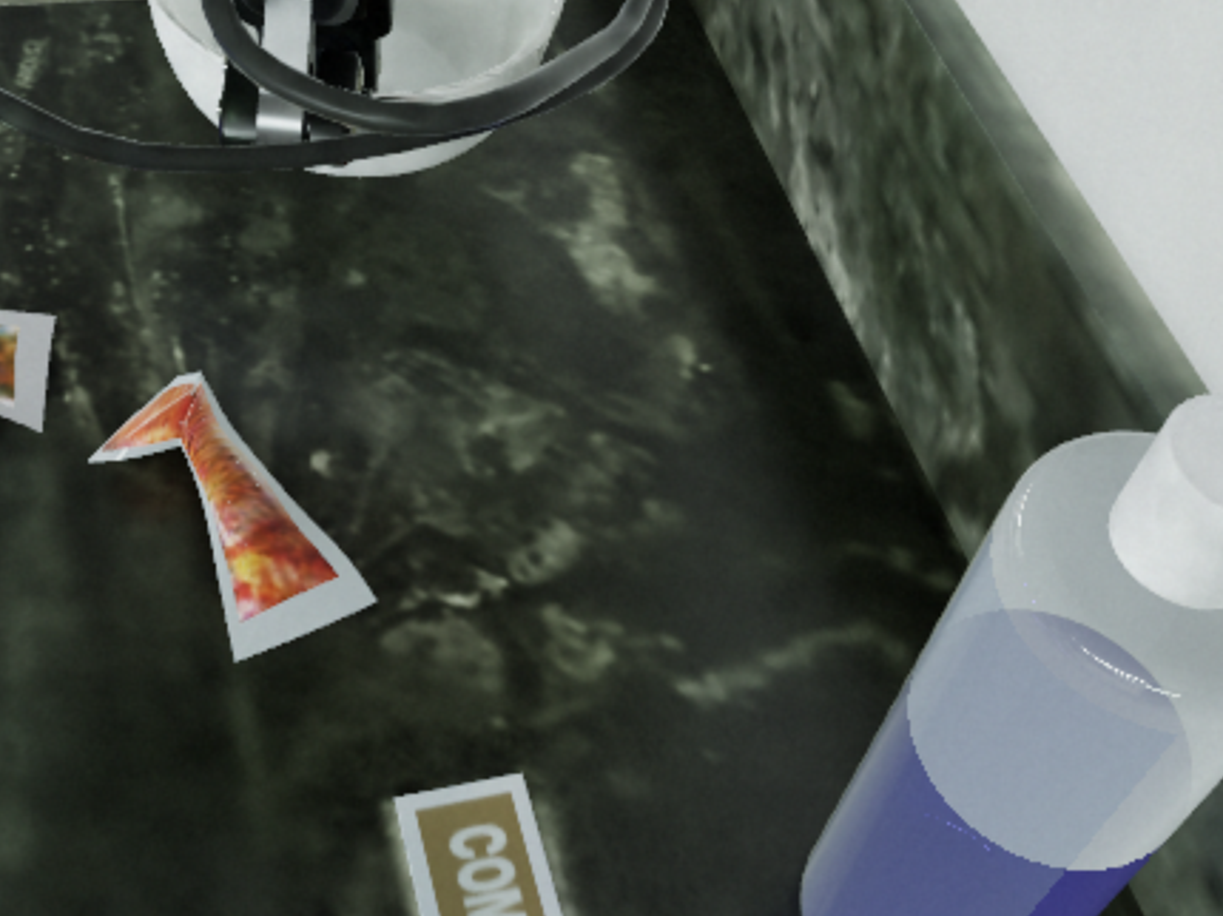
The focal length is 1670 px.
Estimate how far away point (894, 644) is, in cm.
44.5
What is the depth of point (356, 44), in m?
0.386
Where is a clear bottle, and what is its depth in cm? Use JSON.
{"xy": [1008, 712], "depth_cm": 28.5}
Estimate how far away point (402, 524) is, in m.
0.445
